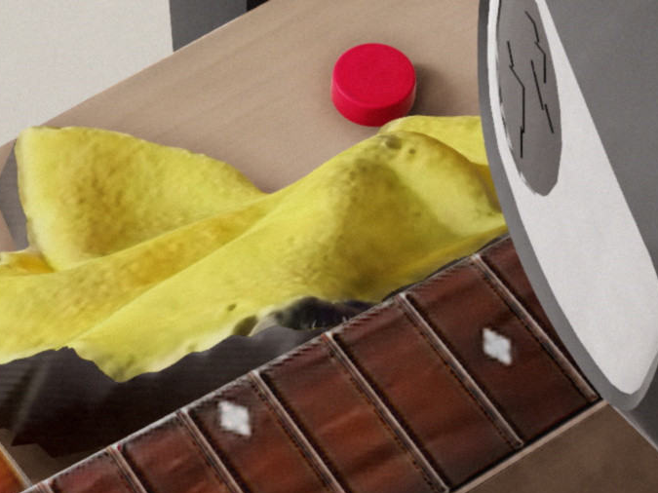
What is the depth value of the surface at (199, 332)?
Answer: Looks like 15.9 inches.
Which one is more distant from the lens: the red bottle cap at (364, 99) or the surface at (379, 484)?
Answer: The red bottle cap at (364, 99) is the more distant one.
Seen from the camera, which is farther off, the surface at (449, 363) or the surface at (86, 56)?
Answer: The surface at (86, 56), by depth.
